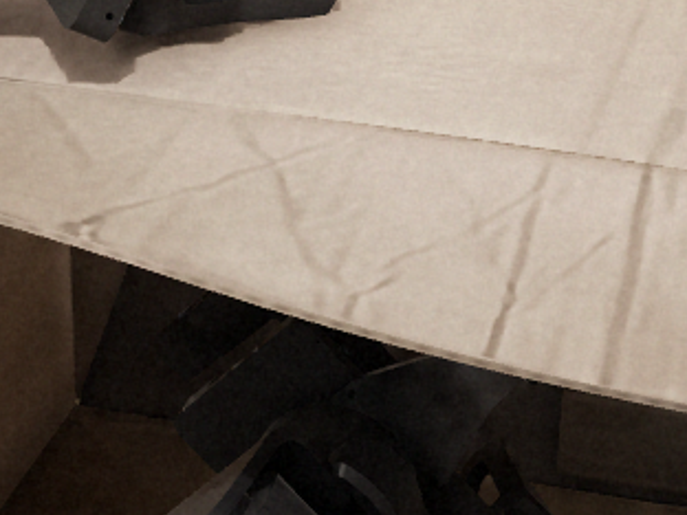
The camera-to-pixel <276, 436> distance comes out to 65.7 centimetres.
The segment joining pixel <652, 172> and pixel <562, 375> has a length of 9.9 centimetres.
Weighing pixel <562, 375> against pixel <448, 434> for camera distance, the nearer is pixel <562, 375>.
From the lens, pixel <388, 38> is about 70.1 centimetres away.
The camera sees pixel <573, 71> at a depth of 68.2 centimetres.
